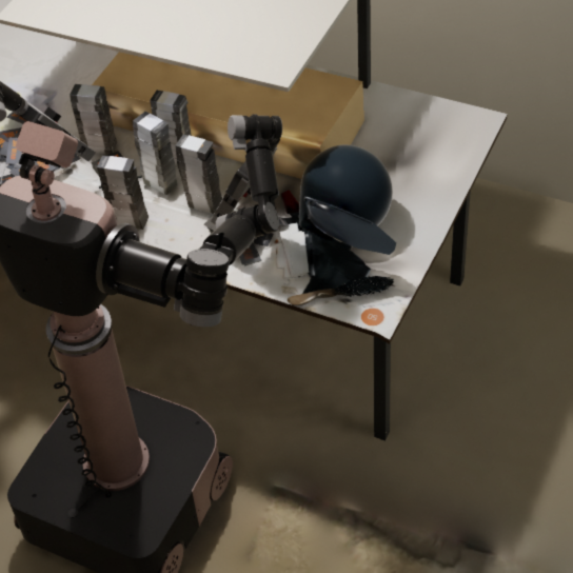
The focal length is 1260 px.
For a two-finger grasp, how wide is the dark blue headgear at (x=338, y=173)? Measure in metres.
roughly 0.24 metres
